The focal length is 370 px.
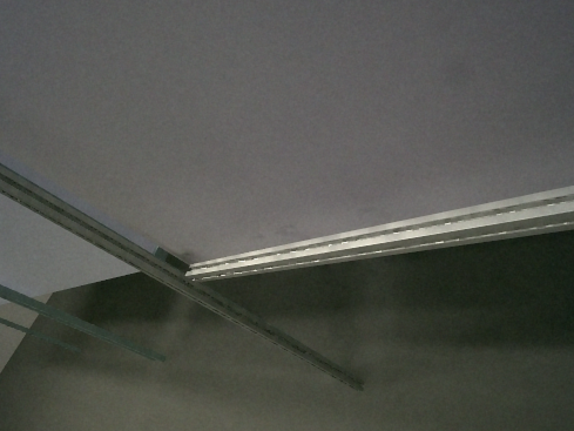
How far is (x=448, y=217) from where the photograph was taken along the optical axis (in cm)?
41.6

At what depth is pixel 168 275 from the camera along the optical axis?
0.774 m

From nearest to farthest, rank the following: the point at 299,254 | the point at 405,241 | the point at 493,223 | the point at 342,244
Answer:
the point at 493,223 < the point at 405,241 < the point at 342,244 < the point at 299,254

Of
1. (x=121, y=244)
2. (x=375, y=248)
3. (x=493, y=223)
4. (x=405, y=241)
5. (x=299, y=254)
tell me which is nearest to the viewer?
(x=493, y=223)

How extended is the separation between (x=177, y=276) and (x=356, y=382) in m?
0.689

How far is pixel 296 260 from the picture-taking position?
567 mm

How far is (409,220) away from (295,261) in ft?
0.629

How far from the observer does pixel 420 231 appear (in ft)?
1.413

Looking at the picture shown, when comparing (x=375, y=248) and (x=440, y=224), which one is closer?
(x=440, y=224)

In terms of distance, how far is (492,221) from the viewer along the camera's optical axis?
0.377 meters

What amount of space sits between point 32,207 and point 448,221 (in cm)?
65.3

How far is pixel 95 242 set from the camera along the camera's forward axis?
68.6cm

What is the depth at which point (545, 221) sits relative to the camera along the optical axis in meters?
0.350

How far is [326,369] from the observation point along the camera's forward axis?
1.046 m

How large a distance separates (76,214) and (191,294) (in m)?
0.271

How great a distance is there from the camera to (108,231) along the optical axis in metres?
0.697

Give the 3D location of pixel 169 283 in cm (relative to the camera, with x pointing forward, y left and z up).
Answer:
(77.0, 24.1, -14.0)

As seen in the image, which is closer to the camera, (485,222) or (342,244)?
(485,222)

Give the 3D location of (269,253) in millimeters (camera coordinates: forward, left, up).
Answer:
(618, 29, -62)

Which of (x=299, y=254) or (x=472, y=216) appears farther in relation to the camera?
(x=299, y=254)

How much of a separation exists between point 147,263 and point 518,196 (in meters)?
0.635

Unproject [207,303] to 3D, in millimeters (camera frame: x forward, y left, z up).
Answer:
(816, 174, -192)

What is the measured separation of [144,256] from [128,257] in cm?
3.2
